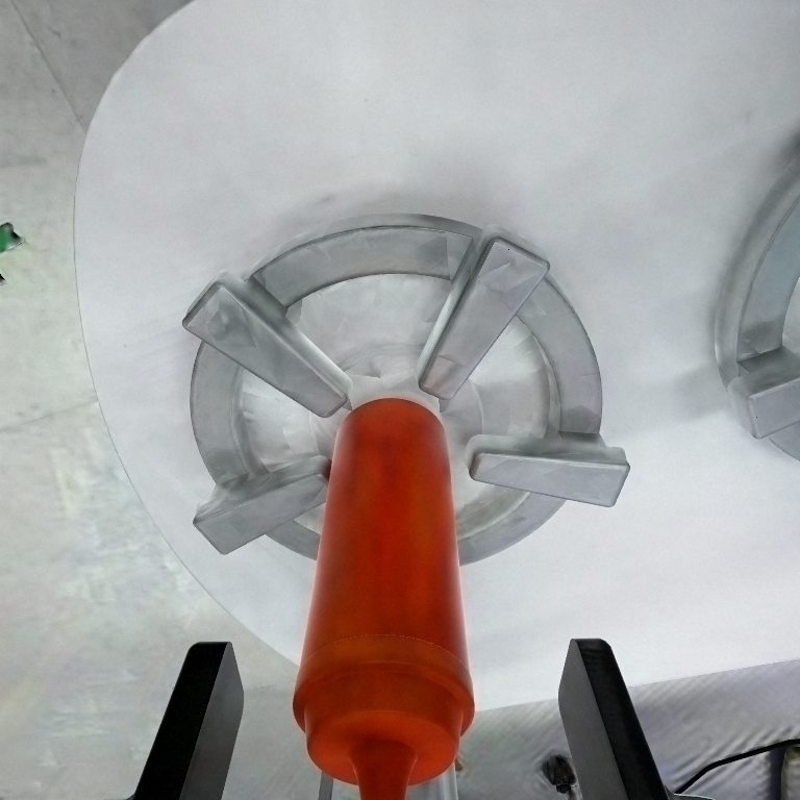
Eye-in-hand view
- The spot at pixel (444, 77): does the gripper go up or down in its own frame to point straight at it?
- up
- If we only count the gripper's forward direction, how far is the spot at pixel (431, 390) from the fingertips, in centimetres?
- ~6.0 centimetres
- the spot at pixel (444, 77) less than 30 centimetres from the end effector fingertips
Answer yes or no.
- yes
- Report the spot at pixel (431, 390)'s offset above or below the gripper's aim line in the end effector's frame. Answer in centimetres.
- up 2.7 centimetres
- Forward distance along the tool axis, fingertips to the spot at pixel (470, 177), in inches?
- ~3.3 inches
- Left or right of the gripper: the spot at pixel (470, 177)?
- right
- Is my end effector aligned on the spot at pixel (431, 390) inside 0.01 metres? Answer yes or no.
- no
